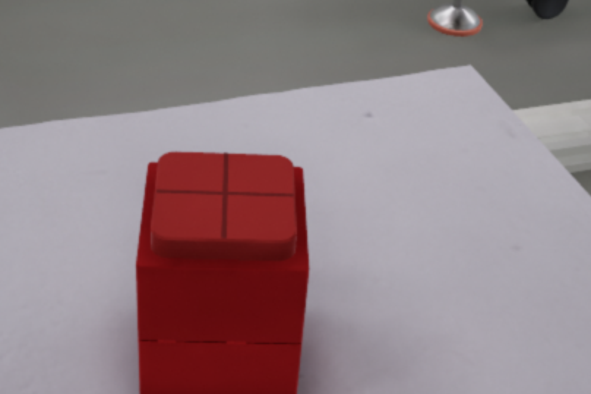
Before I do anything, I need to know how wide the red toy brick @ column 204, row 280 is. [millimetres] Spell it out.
Thirty-one millimetres.
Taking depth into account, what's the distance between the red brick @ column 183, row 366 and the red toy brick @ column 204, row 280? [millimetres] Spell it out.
Twenty-three millimetres.
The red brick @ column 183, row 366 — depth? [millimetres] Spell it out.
Two hundred fourteen millimetres.
